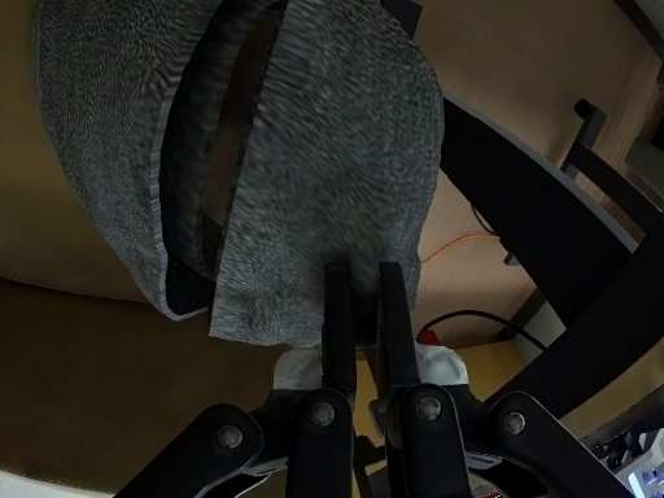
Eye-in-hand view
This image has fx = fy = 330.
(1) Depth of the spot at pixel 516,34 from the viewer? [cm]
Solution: Roughly 63 centimeters.
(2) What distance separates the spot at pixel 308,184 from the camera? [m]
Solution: Roughly 0.09 meters.
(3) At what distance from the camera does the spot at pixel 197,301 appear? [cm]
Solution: Roughly 18 centimeters.
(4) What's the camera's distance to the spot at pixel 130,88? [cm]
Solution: Roughly 8 centimeters.
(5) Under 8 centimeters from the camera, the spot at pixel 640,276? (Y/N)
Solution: N.
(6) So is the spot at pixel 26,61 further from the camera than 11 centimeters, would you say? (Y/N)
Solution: Y.
